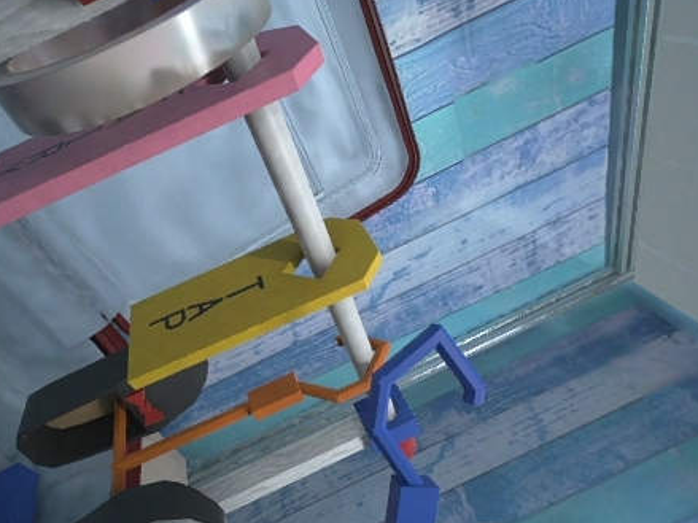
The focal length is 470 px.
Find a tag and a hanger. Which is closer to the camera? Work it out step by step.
Tag: pixel (193, 309), depth ≈ 23.5 cm
Hanger: pixel (422, 498), depth ≈ 17.6 cm
Depths: 17.6 < 23.5
Answer: hanger
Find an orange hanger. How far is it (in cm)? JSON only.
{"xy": [277, 399], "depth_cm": 28.1}
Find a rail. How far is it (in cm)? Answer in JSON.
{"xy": [302, 207], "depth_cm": 20.2}
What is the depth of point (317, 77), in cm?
50.4
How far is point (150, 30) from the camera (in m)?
0.11
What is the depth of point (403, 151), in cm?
56.8
